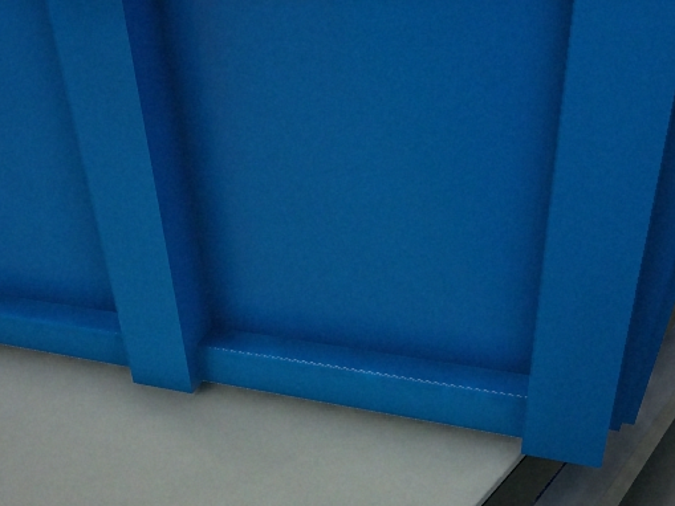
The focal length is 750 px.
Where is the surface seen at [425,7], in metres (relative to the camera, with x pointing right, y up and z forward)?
(0.012, 0.034, 0.103)

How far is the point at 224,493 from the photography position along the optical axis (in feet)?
0.396

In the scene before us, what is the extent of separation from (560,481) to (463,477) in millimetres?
33

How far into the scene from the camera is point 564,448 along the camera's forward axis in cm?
12.3

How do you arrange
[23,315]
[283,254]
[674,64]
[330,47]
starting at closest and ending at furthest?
[674,64]
[330,47]
[283,254]
[23,315]

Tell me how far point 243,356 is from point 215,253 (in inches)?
0.79

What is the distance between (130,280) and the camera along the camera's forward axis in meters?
0.134

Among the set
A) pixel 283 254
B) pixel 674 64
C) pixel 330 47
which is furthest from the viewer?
pixel 283 254

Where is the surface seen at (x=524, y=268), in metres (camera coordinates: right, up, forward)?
(0.030, -0.002, 0.120)

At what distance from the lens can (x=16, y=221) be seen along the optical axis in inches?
5.89

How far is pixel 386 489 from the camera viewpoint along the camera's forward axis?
0.121 metres

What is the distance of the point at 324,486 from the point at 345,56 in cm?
6.8

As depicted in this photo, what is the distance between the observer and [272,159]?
124mm

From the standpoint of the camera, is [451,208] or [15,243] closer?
[451,208]

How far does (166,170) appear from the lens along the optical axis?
124mm

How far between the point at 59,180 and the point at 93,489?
0.057 metres

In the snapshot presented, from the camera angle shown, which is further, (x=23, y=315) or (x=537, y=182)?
(x=23, y=315)

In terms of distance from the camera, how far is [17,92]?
13.3cm

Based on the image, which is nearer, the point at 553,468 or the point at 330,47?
the point at 330,47

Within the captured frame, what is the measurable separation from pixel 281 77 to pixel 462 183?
0.106ft

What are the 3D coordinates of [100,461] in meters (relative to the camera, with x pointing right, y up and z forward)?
(-0.041, -0.036, 0.128)

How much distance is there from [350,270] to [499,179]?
1.25 inches

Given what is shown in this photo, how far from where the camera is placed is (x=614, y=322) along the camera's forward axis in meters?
0.109
